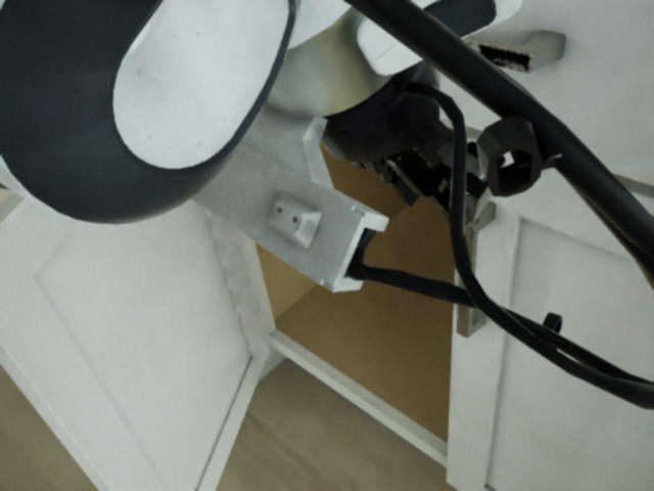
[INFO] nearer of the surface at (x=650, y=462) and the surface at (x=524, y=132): surface at (x=524, y=132)
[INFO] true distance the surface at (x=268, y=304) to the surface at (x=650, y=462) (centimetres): 62
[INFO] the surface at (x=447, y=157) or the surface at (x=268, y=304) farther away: surface at (x=268, y=304)
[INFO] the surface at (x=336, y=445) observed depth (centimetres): 104
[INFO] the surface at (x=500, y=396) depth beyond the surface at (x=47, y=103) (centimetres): 50
